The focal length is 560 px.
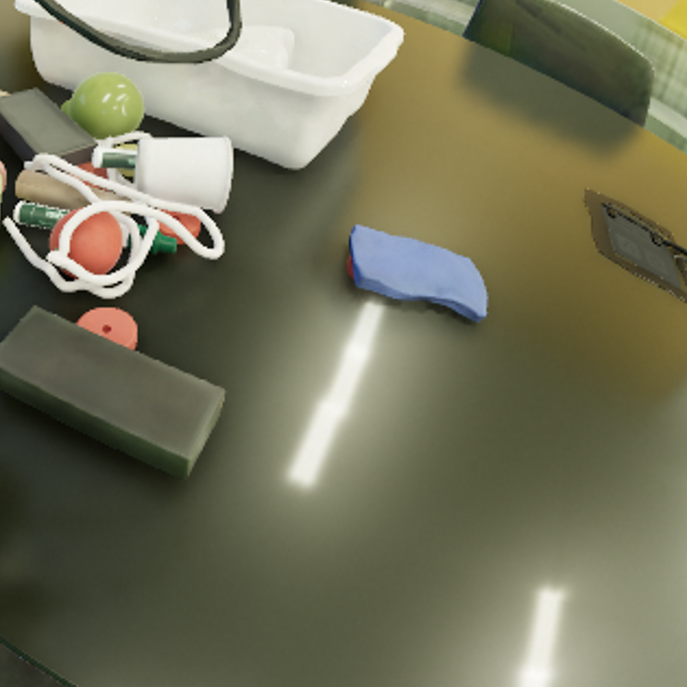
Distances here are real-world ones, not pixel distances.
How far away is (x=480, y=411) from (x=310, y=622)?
0.182 meters

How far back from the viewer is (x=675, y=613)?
12.12 inches

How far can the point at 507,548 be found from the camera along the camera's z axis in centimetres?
30.6

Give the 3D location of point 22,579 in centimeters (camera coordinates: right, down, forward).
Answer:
(-14.0, 11.3, 20.9)

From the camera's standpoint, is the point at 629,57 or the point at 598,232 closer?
the point at 598,232

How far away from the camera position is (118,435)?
0.255 metres

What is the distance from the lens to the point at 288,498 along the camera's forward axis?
285mm

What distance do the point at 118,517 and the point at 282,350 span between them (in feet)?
0.484

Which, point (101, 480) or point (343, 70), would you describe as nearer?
point (101, 480)

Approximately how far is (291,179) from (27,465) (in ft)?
1.092

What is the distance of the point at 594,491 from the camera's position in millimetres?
353

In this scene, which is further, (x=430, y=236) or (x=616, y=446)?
(x=430, y=236)

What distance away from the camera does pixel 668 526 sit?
354 mm

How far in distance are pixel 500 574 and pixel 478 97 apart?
71.1 centimetres

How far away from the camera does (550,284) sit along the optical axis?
0.495 metres

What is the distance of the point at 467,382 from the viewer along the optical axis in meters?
0.381

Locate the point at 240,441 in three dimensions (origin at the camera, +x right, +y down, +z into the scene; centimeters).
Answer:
(-5.5, 5.4, 29.7)
